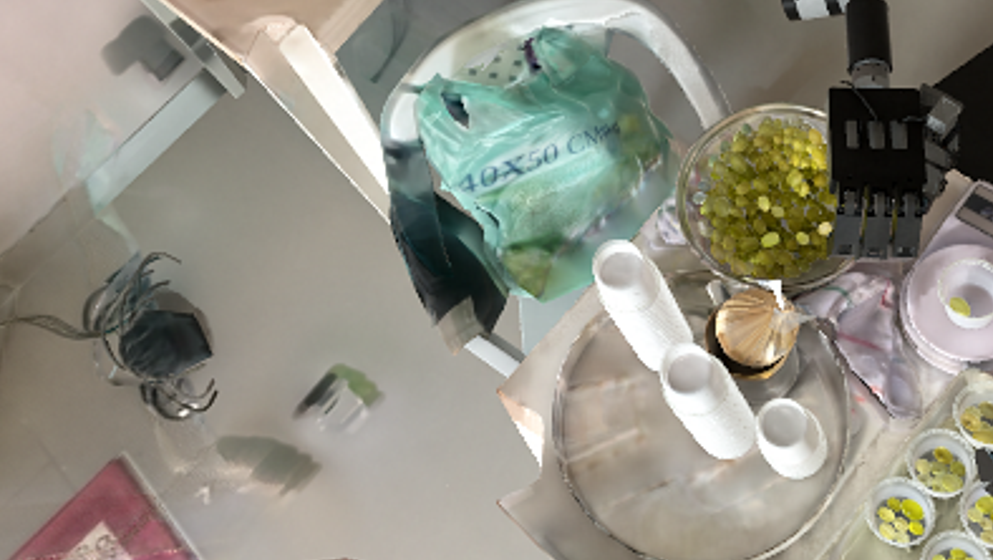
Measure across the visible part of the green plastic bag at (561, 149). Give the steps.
Physical size ≈ 33.6 cm
Endpoints: (464, 208), (647, 98)
Size in the image = √((647 − 464)² + (208 − 98)²) = 214 px
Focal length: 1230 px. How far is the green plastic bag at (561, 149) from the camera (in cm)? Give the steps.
Depth = focal length × physical size ÷ size in the image = 1230 × 33.6 ÷ 214 = 193.1 cm
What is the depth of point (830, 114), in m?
1.384
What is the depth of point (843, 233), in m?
1.346
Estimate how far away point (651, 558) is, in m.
1.448
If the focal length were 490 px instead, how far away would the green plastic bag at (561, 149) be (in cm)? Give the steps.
Depth = focal length × physical size ÷ size in the image = 490 × 33.6 ÷ 214 = 76.9 cm
